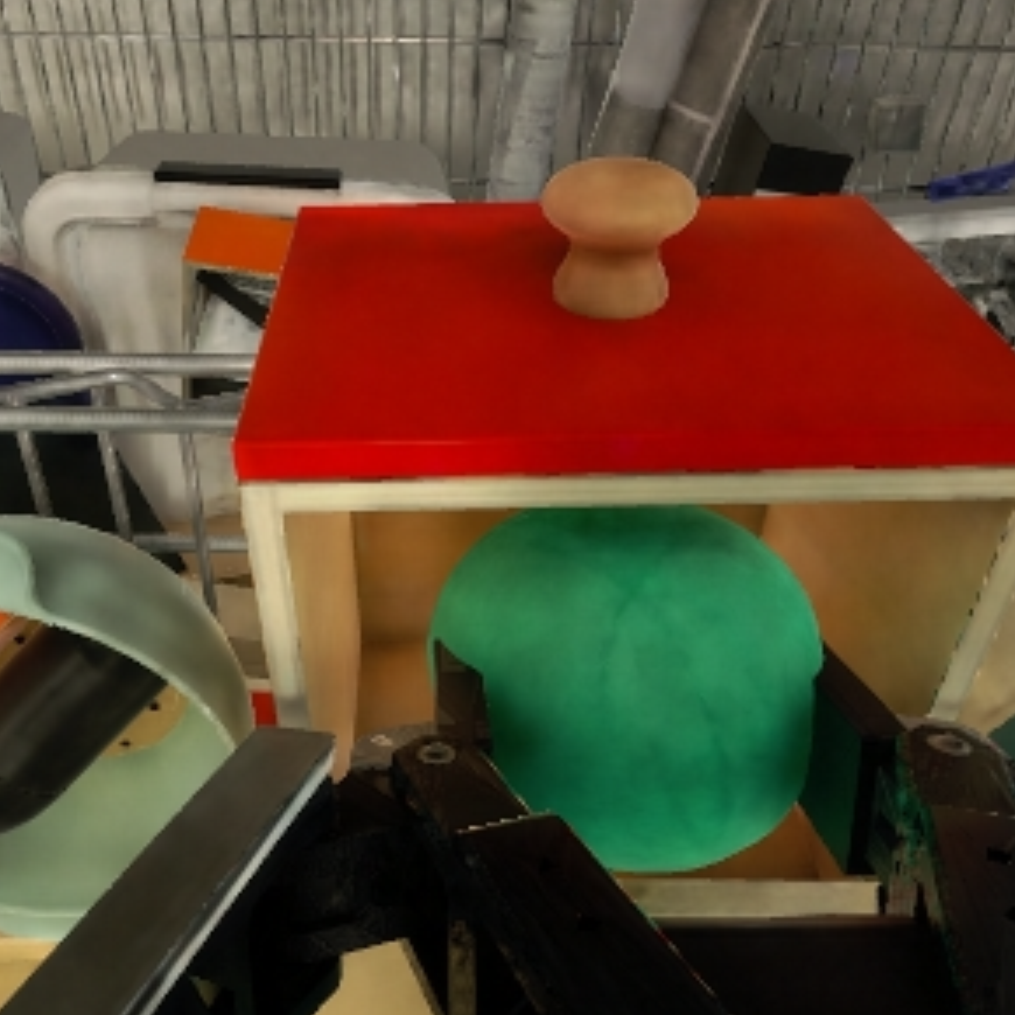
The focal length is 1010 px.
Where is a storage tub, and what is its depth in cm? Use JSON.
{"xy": [162, 145], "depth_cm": 72.6}
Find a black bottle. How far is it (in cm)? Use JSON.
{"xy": [75, 691], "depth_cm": 23.4}
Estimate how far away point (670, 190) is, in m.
0.149
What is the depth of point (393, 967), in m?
0.195
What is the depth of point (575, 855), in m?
0.097
